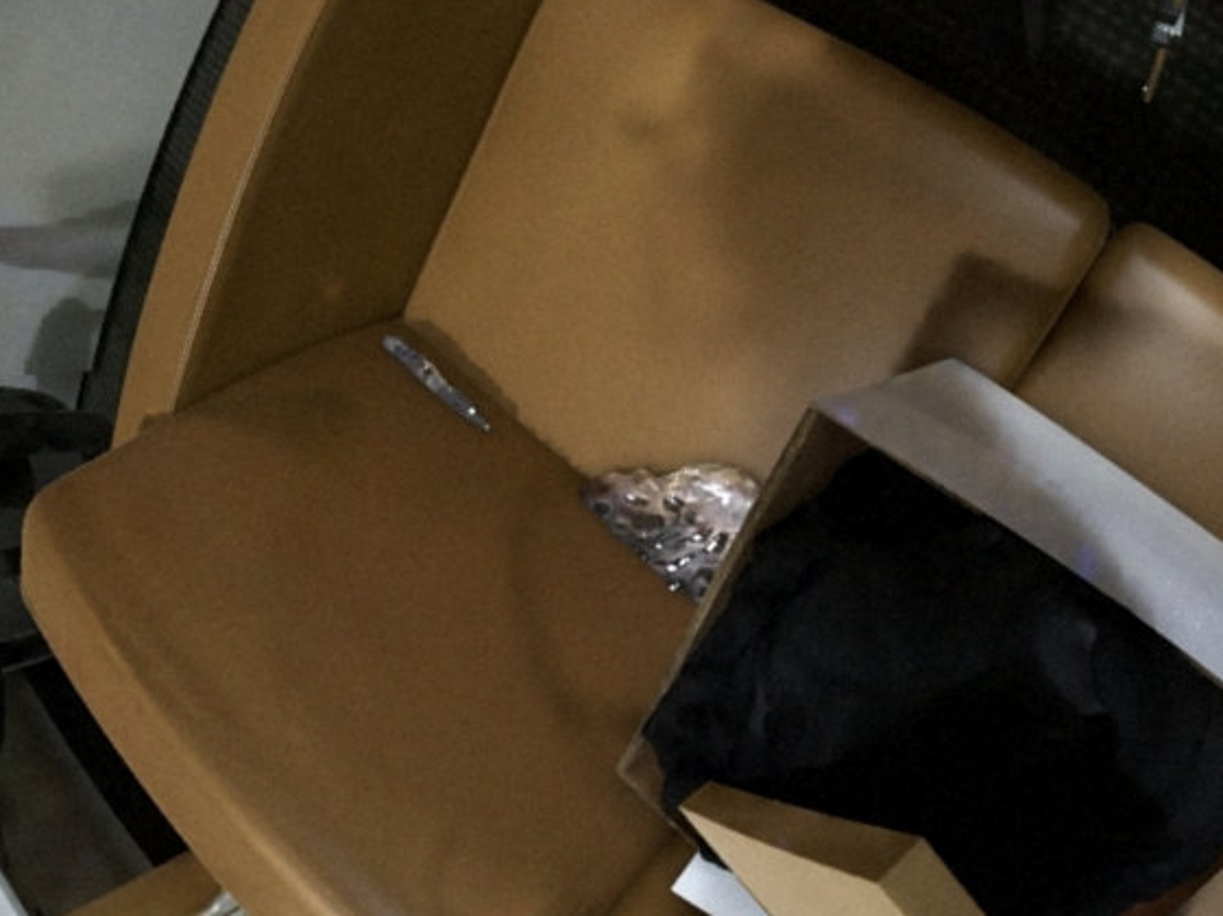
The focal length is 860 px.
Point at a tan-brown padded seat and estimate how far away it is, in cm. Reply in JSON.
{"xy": [733, 275], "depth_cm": 73.1}
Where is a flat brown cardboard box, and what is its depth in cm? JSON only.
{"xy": [796, 866], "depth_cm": 34.4}
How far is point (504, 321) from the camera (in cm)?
84.7
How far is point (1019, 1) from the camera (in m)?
0.805
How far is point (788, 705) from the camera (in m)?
0.427
